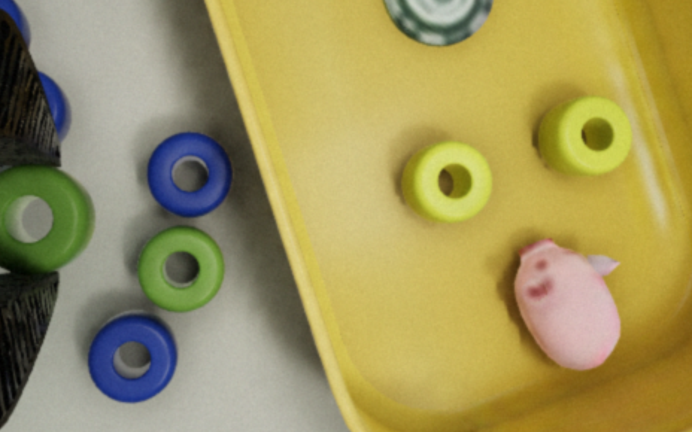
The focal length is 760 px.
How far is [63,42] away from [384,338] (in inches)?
5.89

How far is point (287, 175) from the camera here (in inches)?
10.32

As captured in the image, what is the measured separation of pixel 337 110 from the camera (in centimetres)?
26.6

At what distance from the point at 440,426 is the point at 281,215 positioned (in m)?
0.111

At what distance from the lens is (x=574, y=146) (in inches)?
10.29

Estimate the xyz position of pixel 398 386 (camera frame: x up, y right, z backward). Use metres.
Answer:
(-0.059, 0.018, -0.269)

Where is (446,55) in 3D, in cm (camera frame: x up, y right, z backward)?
(5.8, 3.6, -27.4)

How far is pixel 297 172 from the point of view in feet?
0.863

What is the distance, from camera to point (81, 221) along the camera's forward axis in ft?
0.605

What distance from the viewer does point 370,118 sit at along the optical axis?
268 mm

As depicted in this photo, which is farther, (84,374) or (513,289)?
(513,289)

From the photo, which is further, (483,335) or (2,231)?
(483,335)

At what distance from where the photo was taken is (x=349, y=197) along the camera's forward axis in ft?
0.874

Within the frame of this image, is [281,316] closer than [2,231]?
No

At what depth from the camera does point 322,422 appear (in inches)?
10.49

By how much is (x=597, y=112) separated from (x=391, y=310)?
9.8cm

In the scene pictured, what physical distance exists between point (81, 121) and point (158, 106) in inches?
1.04
